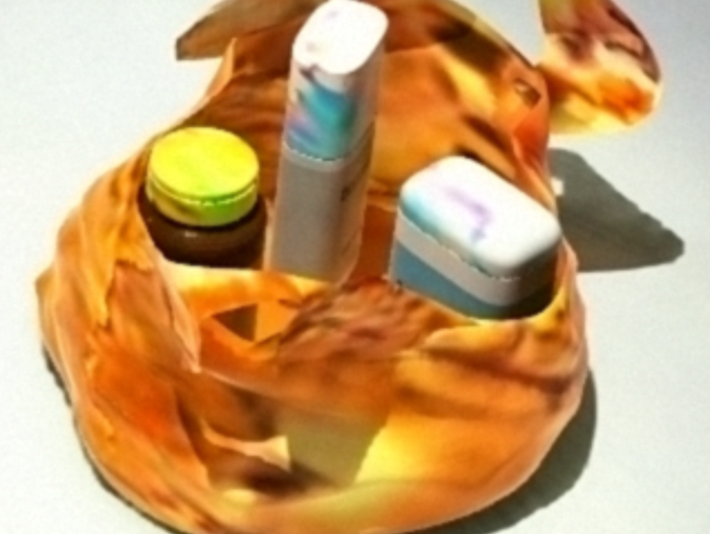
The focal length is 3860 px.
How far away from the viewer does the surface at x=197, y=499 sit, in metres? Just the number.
1.36
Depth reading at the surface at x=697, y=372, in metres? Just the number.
1.47
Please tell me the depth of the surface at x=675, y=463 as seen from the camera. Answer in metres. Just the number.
1.43
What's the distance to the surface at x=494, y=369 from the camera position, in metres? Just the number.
1.36
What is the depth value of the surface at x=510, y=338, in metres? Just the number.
1.36
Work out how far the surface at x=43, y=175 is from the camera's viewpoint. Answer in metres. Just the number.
1.53
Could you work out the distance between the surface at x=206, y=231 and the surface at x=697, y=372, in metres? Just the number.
0.22
